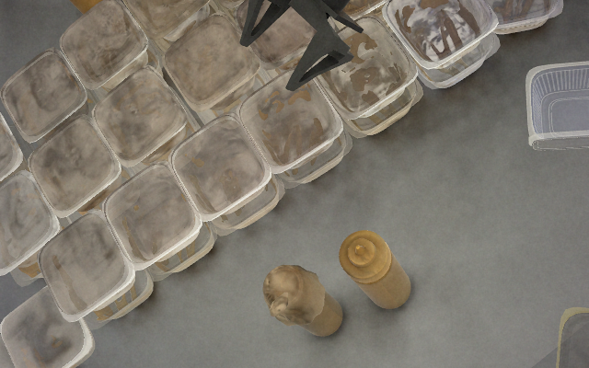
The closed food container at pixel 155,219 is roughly 0.11 meters across.
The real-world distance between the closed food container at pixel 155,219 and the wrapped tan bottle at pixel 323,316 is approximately 0.26 meters.
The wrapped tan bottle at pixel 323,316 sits 0.99 meters from the camera.
